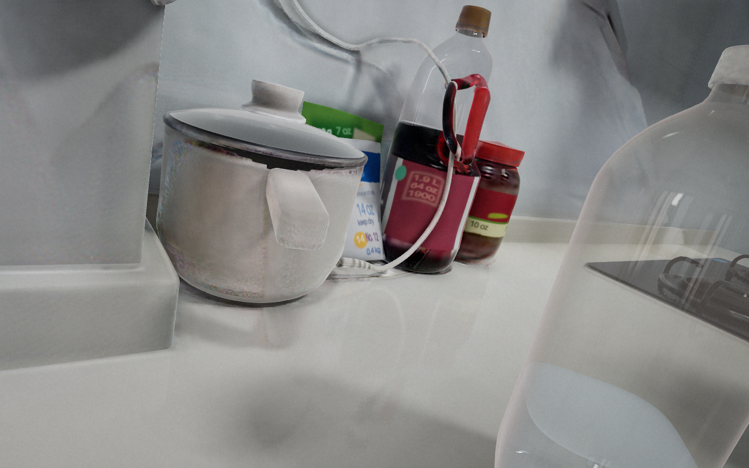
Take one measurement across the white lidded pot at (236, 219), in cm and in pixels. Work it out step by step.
Physical span ≈ 14.9 cm
Opposite edges: (158, 203), (345, 242)
Span in pixels = √((345 - 158)² + (242 - 203)²) = 191 px
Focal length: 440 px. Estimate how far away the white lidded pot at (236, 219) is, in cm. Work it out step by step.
Depth = focal length × physical span / span in pixels = 440 × 14.9 / 191 = 34.3 cm
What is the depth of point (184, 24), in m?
0.398
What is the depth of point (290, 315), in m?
0.355
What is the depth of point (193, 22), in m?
0.401
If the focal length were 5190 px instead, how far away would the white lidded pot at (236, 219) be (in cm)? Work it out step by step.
Depth = focal length × physical span / span in pixels = 5190 × 14.9 / 191 = 404.9 cm
